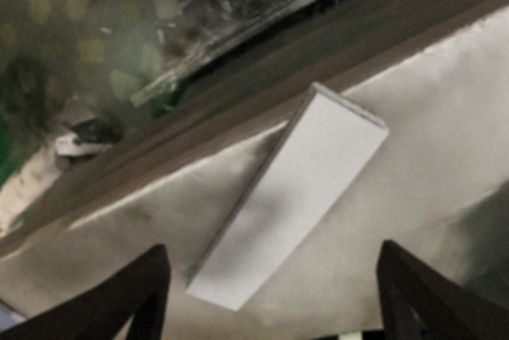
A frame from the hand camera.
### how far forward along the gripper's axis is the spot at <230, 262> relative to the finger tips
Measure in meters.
0.058 m

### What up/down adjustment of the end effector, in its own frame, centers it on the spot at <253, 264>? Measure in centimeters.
down 6.2 cm

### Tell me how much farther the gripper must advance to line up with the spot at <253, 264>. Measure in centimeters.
5.8 cm

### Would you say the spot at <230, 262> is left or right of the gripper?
left

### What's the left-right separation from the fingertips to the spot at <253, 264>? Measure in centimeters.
left 1.0 cm

